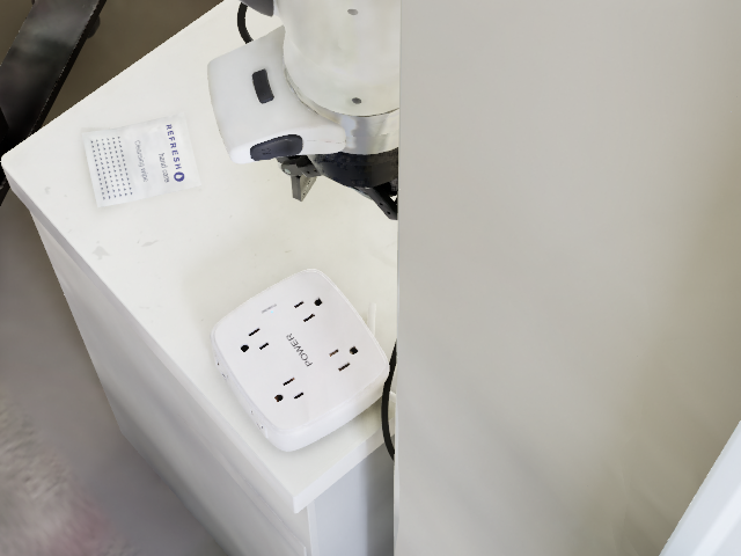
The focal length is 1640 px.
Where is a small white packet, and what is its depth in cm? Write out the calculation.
Position in the image: (154, 167)
Endpoints: (89, 171), (192, 149)
Apparent span = √((192 − 89)² + (171 − 149)²) = 105 px
Real span ≈ 8.0 cm
Distance = focal length × real span / apparent span = 1640 × 8.0 / 105 = 125.0 cm
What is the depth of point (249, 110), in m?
0.926
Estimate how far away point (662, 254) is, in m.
0.528
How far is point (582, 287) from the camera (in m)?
0.602
